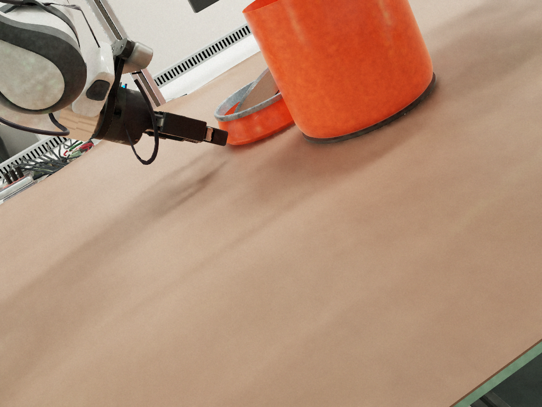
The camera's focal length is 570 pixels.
[INFO] point (470, 105) depth estimate: 59 centimeters
[INFO] estimated 3D distance, point (124, 177) to point (393, 297): 71 centimeters
[INFO] farther from camera (point (186, 343) vs point (393, 297)): Point (186, 343)
[INFO] camera depth of point (124, 177): 101 centimeters
[INFO] camera range to point (453, 210): 44 centimeters
[INFO] depth reading for point (117, 32): 127 centimeters
